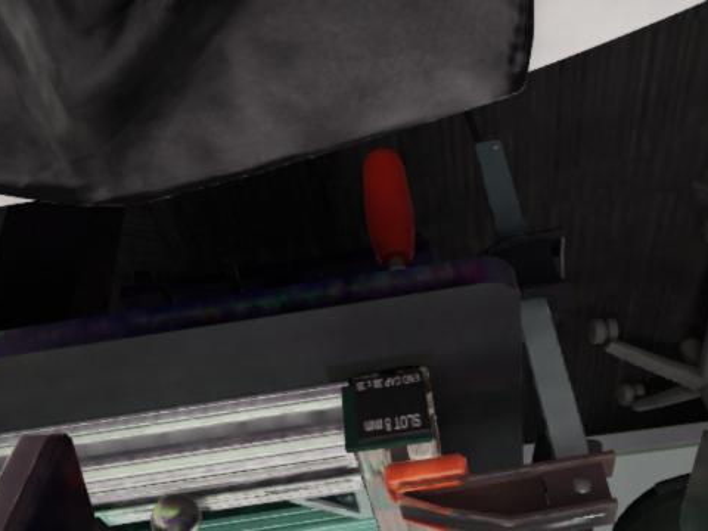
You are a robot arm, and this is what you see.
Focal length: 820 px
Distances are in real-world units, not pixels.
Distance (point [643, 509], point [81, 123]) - 148 cm.
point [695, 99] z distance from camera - 133 cm.
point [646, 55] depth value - 126 cm.
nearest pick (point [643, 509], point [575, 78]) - Point [575, 78].
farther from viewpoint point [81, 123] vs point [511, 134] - Point [511, 134].
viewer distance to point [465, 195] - 147 cm.
